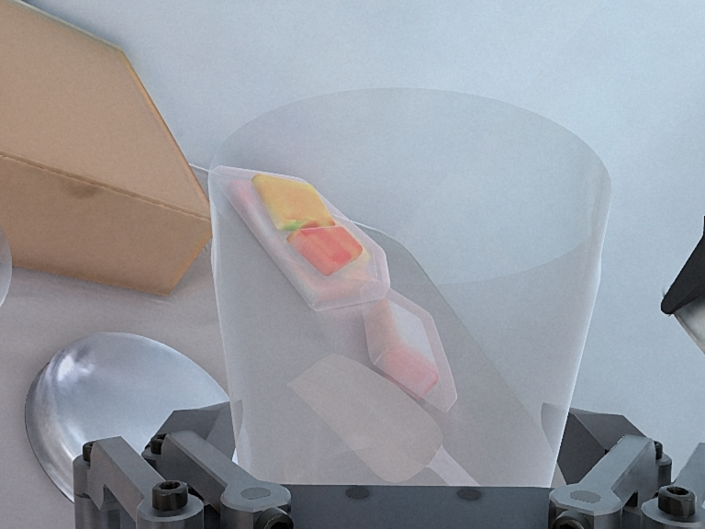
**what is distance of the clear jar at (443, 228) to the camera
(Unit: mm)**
229 millimetres.

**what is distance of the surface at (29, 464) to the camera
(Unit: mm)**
271 millimetres.

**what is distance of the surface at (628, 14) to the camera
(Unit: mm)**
636 millimetres.

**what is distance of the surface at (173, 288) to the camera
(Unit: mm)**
413 millimetres.

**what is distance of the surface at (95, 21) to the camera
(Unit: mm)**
455 millimetres.

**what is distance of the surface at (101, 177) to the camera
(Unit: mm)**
334 millimetres.

